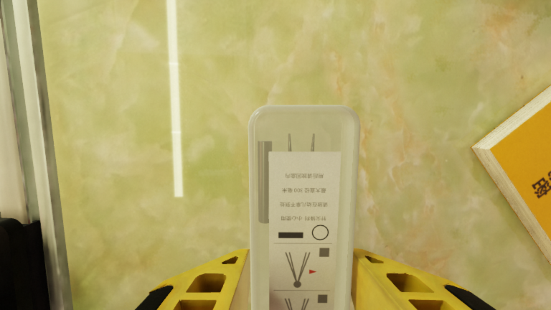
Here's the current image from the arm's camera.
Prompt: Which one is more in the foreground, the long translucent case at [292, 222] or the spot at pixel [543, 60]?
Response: The long translucent case at [292, 222]

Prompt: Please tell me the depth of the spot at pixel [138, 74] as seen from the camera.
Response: 15.7 centimeters

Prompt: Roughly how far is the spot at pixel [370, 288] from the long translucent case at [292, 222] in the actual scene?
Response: 3.4 centimeters

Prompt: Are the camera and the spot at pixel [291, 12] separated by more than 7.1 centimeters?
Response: Yes

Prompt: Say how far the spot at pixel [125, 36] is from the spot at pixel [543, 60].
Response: 32.8 centimeters

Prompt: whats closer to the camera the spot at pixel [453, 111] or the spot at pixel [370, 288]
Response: The spot at pixel [370, 288]

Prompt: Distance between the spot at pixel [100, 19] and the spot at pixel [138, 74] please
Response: 4.6 centimeters

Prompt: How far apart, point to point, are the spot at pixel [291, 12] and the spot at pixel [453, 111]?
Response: 15.2 centimeters

